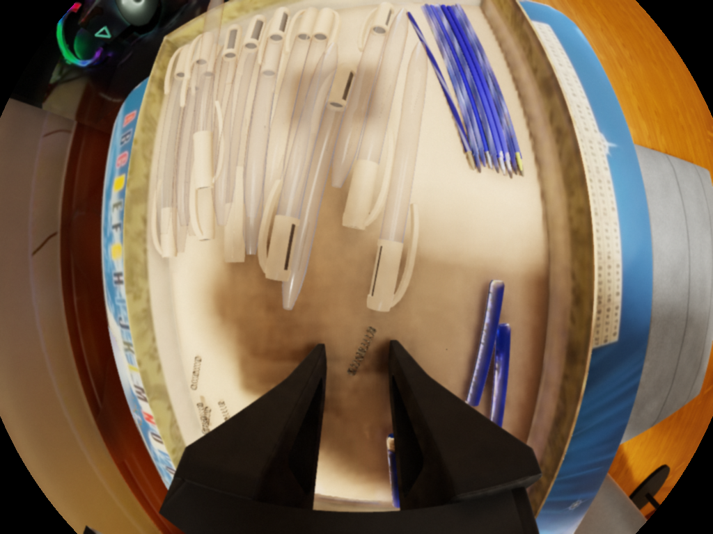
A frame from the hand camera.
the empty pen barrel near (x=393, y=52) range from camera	4 inches
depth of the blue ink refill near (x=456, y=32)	4 inches
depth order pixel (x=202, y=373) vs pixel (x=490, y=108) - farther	pixel (x=202, y=373)
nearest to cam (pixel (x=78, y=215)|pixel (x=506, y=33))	pixel (x=506, y=33)
